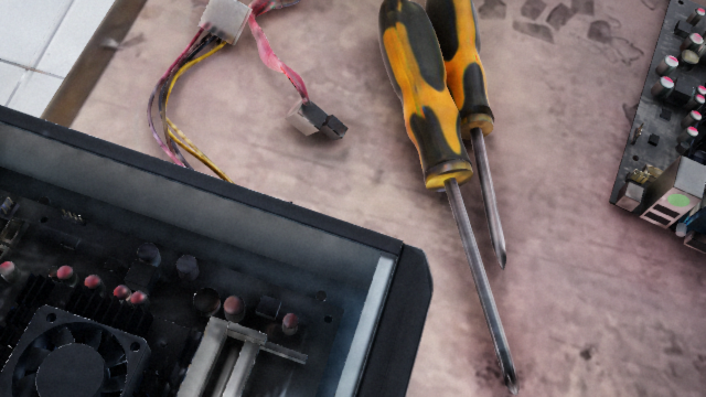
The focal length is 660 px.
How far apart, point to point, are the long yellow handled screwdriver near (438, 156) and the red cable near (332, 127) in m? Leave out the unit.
0.055
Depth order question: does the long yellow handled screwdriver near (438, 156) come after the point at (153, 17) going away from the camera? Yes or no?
no
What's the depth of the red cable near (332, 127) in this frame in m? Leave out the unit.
0.325
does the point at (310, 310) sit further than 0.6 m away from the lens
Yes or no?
no
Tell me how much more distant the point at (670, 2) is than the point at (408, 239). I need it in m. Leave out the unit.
0.098
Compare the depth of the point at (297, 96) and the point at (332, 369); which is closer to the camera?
point at (332, 369)
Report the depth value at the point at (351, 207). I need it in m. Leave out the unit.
0.318
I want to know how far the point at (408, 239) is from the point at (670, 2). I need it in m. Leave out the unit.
0.244
